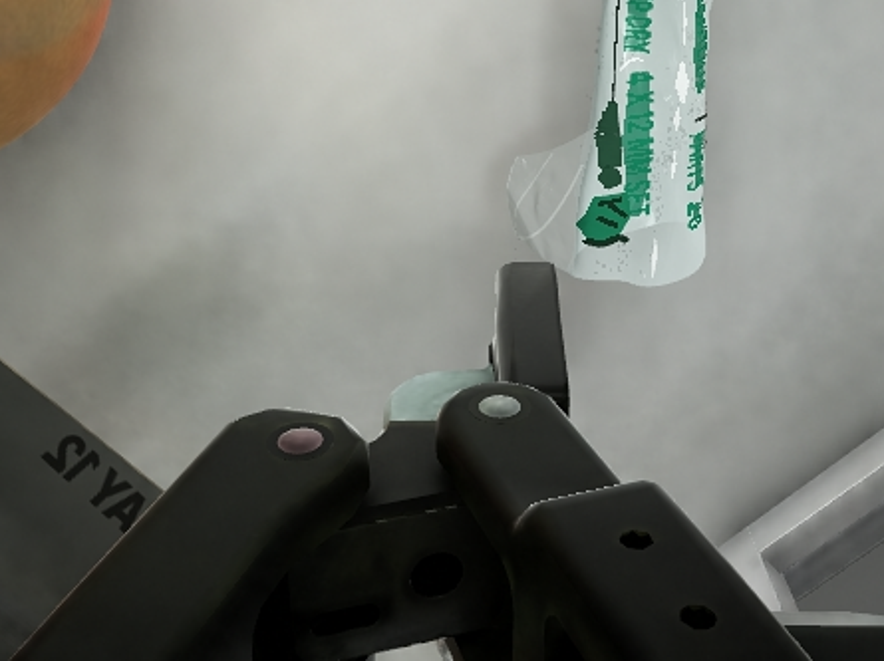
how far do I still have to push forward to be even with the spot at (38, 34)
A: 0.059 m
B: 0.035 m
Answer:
B
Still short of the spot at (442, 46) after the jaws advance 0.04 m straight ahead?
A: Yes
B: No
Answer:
A
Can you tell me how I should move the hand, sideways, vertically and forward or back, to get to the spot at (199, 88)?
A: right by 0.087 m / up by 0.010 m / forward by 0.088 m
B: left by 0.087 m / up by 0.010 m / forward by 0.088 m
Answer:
B
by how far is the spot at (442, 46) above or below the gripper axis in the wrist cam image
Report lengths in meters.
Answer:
up by 0.018 m
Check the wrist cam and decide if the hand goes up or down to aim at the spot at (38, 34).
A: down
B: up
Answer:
B
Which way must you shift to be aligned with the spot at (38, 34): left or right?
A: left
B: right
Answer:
A
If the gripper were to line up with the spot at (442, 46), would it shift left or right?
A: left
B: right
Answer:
A
